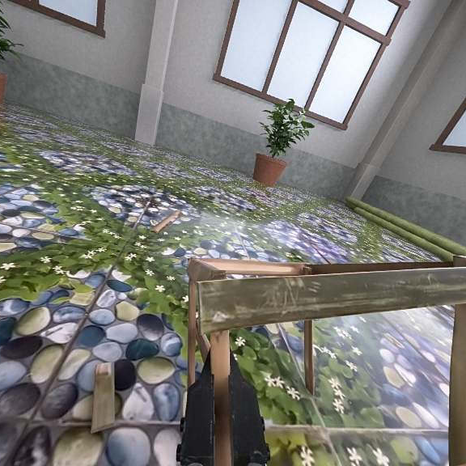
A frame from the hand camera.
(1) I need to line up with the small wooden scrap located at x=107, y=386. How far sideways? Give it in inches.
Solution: left by 5.9 inches
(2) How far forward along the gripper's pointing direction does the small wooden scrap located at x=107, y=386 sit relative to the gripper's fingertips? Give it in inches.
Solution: 4.3 inches
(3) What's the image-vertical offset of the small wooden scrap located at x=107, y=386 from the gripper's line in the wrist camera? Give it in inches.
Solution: down by 6.8 inches
